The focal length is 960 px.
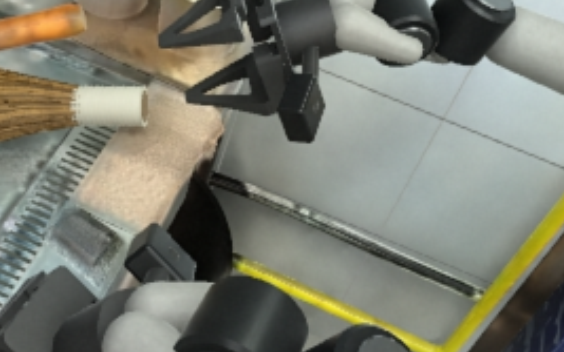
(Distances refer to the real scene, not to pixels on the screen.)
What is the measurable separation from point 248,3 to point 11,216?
0.381m

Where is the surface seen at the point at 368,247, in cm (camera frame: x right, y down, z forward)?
(15.1, 12.7, 170.1)

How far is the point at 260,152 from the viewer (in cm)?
166.4

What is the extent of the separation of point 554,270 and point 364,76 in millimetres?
477

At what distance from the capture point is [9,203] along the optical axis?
1.027 metres

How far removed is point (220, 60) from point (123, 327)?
0.742 m

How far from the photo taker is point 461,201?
5.289ft

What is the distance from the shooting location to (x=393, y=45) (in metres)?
0.809

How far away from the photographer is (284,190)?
1707 millimetres

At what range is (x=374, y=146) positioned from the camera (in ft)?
5.208

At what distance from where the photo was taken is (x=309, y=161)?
164.6 cm

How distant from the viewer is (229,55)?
120.1 cm

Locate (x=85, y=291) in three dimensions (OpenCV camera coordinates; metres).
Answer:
(-0.115, 0.068, 0.552)

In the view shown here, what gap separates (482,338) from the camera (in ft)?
5.932

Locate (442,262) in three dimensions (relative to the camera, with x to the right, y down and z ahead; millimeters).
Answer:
(281, 153, 1713)
